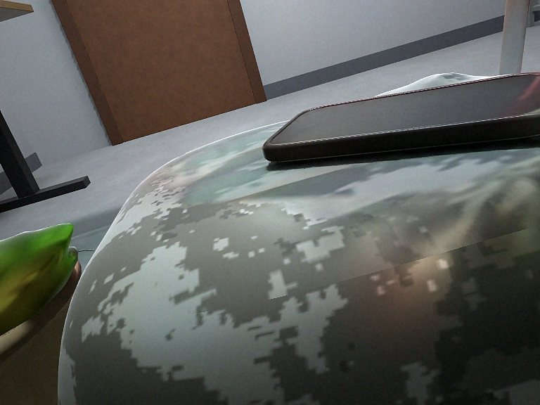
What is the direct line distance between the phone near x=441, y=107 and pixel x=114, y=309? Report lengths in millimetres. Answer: Looks like 202 millimeters.
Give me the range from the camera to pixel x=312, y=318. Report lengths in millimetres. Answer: 154 millimeters or so.
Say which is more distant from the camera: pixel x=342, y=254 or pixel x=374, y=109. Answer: Pixel x=374, y=109, I'd say.
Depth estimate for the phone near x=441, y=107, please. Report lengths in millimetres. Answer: About 249 millimeters.
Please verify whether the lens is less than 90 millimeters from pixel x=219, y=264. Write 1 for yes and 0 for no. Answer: 0
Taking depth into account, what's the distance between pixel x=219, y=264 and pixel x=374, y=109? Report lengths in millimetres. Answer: I'd say 162 millimeters.
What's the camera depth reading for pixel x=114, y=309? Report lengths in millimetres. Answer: Looks like 182 millimeters.
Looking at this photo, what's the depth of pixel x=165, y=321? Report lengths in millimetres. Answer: Looks like 167 millimeters.
